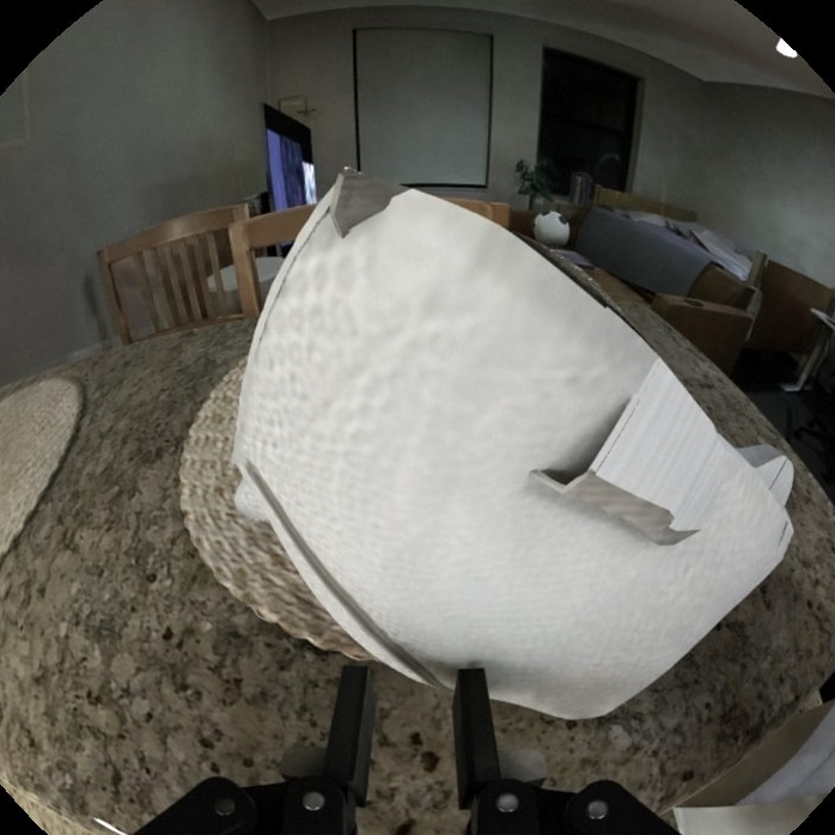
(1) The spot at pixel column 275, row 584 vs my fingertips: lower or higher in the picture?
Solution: higher
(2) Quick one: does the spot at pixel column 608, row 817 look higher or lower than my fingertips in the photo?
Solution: lower
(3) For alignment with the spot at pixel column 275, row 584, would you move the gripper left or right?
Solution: left
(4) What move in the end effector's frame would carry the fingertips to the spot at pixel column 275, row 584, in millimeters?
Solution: left 71 mm, then down 21 mm, then forward 73 mm
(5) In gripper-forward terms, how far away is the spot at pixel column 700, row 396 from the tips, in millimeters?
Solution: ~224 mm
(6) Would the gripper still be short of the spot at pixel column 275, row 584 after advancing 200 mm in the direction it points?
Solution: no
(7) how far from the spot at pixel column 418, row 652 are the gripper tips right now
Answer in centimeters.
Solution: ~1.1 cm
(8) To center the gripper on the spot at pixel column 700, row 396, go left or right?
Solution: right
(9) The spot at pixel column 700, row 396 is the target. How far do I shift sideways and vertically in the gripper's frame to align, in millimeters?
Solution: right 279 mm, then up 56 mm
